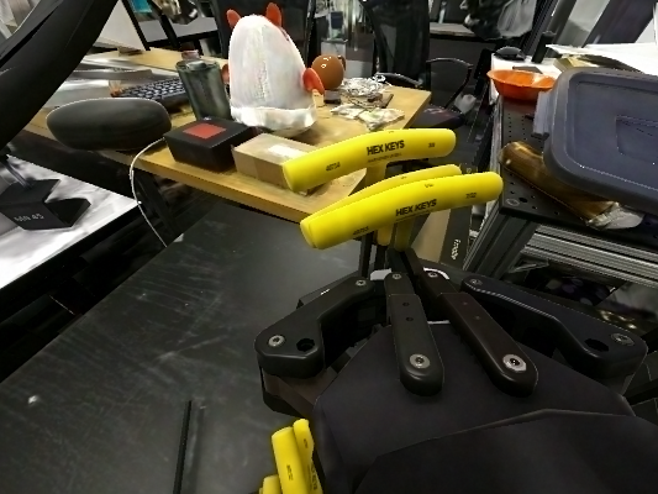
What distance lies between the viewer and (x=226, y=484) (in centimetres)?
21.2

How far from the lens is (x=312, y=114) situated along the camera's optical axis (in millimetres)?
553

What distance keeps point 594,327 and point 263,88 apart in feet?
1.735

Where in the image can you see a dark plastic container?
[611, 152]

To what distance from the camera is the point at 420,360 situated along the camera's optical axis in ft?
0.225

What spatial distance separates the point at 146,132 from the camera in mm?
543

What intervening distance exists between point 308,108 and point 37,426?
1.874ft

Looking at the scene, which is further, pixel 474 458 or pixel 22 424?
pixel 22 424

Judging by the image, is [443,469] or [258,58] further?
[258,58]

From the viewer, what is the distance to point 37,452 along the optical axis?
0.770 feet

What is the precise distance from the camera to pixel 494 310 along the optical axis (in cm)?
11.4

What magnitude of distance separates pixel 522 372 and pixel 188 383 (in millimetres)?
293

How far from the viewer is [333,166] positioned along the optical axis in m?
0.157

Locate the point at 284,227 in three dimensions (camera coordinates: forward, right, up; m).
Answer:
(0.425, -0.068, 0.031)

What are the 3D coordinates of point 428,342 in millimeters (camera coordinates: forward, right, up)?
(76, 30, -28)

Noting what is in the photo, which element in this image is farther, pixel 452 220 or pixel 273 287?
pixel 452 220

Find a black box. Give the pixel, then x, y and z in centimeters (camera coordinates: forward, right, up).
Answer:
(211, 131), at (50.2, -21.4, 21.5)

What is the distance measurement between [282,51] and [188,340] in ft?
1.596

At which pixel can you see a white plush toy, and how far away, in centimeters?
[280, 109], 50.6 centimeters

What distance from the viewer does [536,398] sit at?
0.064 m
